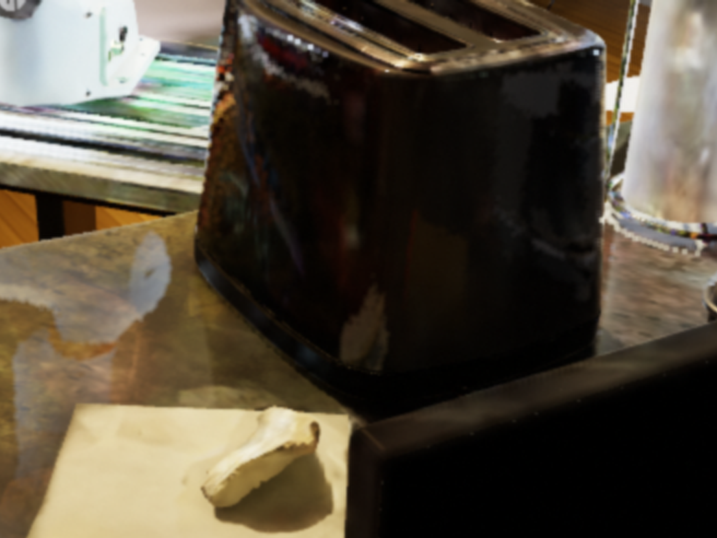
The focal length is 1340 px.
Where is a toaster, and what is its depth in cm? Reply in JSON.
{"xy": [399, 199], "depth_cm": 68.4}
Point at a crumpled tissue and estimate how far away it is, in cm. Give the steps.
Pixel: (231, 485)
Edges: (200, 489), (310, 416)
Size in the image = sqrt((310 - 200)^2 + (489 - 416)^2) = 132 px
Actual size: about 6.6 cm
Distance from the camera = focal length * actual size / size in the image = 1340 * 6.6 / 132 = 67.0 cm
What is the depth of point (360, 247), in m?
0.704
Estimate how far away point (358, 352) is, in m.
0.726
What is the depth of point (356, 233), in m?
0.703
